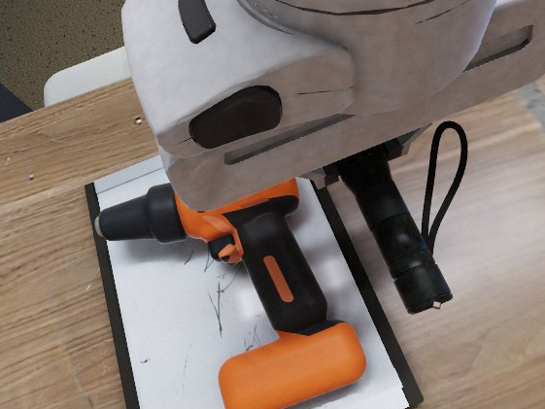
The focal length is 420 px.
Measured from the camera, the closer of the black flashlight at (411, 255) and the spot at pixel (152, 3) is the spot at pixel (152, 3).
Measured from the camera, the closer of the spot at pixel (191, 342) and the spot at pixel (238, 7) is the spot at pixel (238, 7).
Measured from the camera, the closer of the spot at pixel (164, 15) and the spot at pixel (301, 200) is the spot at pixel (164, 15).
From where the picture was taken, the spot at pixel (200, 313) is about 35.0 centimeters away.
